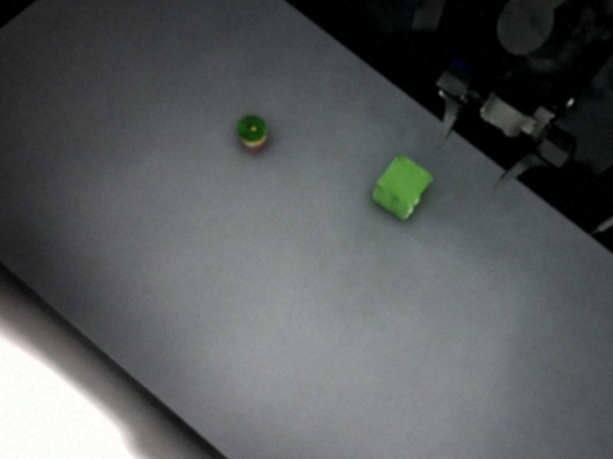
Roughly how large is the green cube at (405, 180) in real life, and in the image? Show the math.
Actual size ≈ 8.2 cm
Edges: (386, 208), (416, 165)
Apparent size = √((416 - 386)² + (208 - 165)²) = 52 px
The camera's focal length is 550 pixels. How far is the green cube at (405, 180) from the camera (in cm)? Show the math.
Distance = focal length × actual size / apparent size = 550 × 8.2 / 52 = 86.7 cm
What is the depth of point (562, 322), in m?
0.817
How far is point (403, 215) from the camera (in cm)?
82.6
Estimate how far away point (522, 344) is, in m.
0.803
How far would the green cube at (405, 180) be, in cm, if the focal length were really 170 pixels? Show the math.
Distance = focal length × actual size / apparent size = 170 × 8.2 / 52 = 26.8 cm
